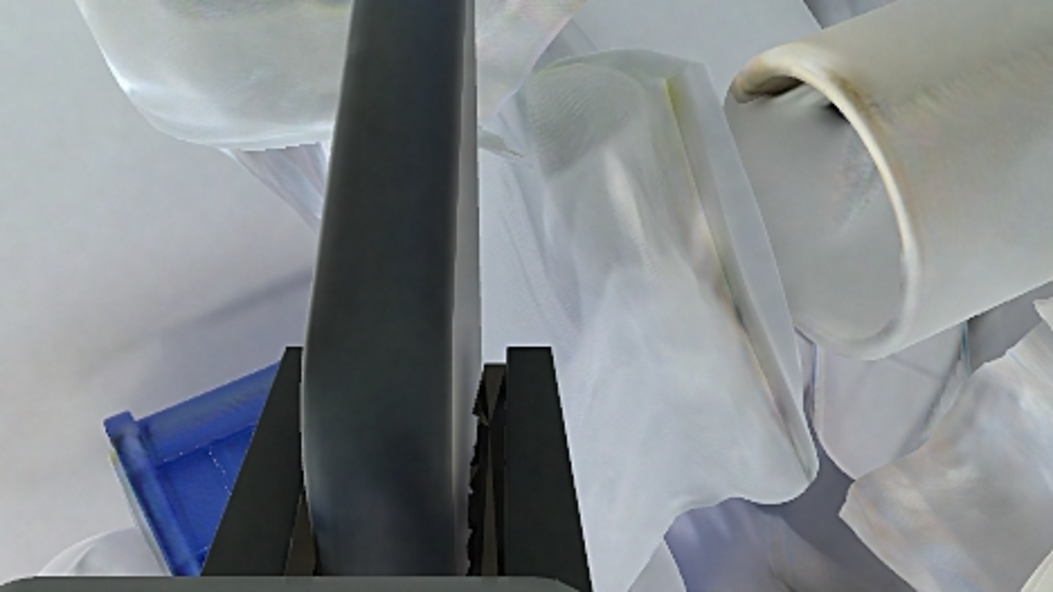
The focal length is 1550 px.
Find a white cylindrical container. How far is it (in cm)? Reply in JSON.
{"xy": [885, 217], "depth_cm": 48.2}
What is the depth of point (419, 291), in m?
0.104
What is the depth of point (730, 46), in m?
0.535
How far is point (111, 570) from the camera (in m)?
1.035
